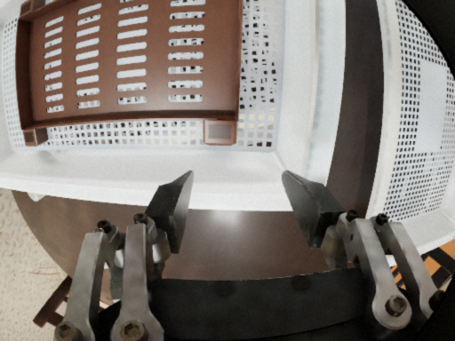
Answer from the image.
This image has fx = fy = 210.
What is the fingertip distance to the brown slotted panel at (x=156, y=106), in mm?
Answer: Measured at the fingertips, my distance to the brown slotted panel at (x=156, y=106) is 137 mm.
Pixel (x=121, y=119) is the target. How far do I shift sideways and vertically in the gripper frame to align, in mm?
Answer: To center pixel (x=121, y=119) on the tool axis, the gripper moves 118 mm to the left and 27 mm up.
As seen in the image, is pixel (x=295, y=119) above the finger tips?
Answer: Yes.
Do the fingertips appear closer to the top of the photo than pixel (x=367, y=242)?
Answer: Yes.
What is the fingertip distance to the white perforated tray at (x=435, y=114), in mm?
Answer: Measured at the fingertips, my distance to the white perforated tray at (x=435, y=114) is 364 mm.
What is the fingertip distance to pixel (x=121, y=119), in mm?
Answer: Measured at the fingertips, my distance to pixel (x=121, y=119) is 146 mm.
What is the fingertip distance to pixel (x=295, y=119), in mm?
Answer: Measured at the fingertips, my distance to pixel (x=295, y=119) is 88 mm.
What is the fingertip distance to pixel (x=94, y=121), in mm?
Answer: Measured at the fingertips, my distance to pixel (x=94, y=121) is 176 mm.
